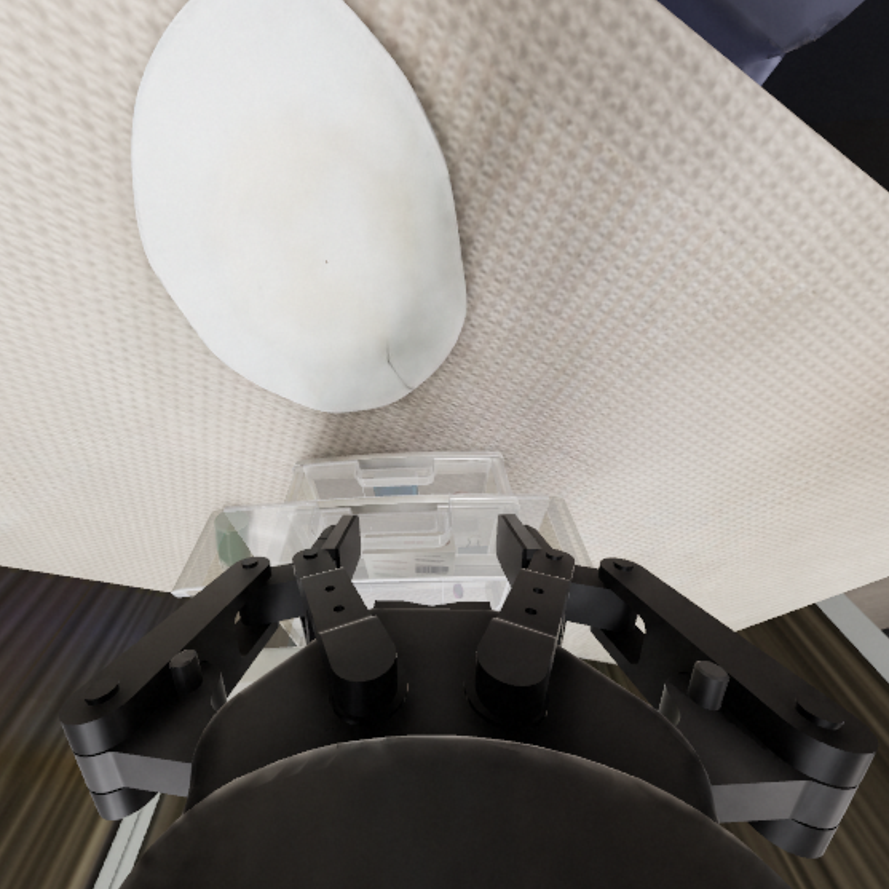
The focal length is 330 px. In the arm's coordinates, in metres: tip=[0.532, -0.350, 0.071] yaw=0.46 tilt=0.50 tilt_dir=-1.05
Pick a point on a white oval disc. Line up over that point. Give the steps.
White oval disc: pixel (257, 64)
Spot straight below the gripper: (417, 379)
Gap right in the image ≈ -0.074 m
Gap up in the image ≈ 0.159 m
Image right, in the arm's axes = (cos(yaw), sin(yaw)) = (cos(0.46), sin(0.46)) = (0.896, 0.444)
Image up, in the arm's axes = (-sin(yaw), cos(yaw)) = (-0.444, 0.896)
Move = gap right × image right + gap up × image up = -0.074 × (0.896, 0.444) + 0.159 × (-0.444, 0.896) = (-0.137, 0.110) m
Goal = tip + move = (0.532, -0.350) + (-0.137, 0.110) = (0.395, -0.240) m
Distance to move = √((-0.137)² + 0.110²) = 0.176 m
Lined up to begin with (within 0.02 m)? 0.176 ≥ 0.02, so no
